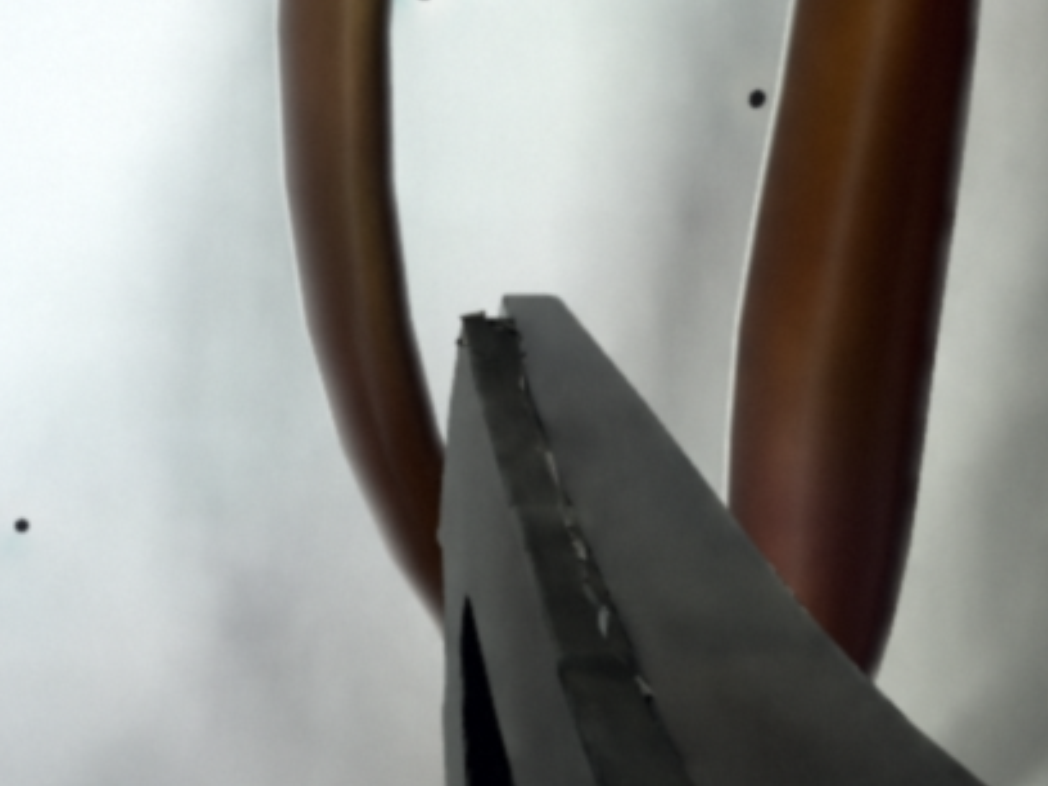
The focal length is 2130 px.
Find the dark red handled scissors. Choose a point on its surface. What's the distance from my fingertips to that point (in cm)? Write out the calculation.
Where the fingertips would meet: pixel (118, 404), depth ≈ 10.1 cm
Dark red handled scissors: pixel (869, 286), depth ≈ 15.2 cm
Forward = object depth - fingertip depth = 15.2 - 10.1 = 5.1 cm
Right of the fingertips ≈ 5.1 cm
Down from the fingertips ≈ -0.6 cm
Straight-line distance = √(forward² + right² + down²) = √(5.1² + 5.1² + (-0.6)²) = 7.2 cm
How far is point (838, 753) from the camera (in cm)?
6.2
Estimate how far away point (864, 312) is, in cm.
15.3
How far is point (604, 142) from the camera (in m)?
0.195
